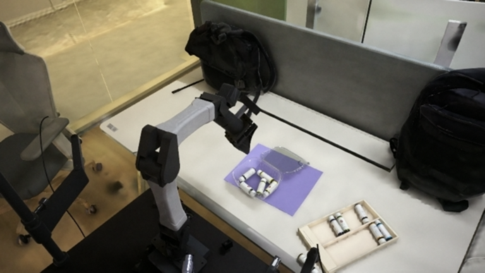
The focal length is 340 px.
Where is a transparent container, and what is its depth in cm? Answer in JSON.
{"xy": [267, 162], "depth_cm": 138.2}
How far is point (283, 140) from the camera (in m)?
1.567
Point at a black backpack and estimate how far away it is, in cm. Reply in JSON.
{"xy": [232, 56], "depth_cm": 168.1}
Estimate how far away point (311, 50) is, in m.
1.550
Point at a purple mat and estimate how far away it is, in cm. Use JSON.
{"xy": [288, 190], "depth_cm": 134.4}
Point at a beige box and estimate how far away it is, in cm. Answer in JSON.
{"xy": [344, 253], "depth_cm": 113.3}
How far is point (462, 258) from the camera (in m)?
1.101
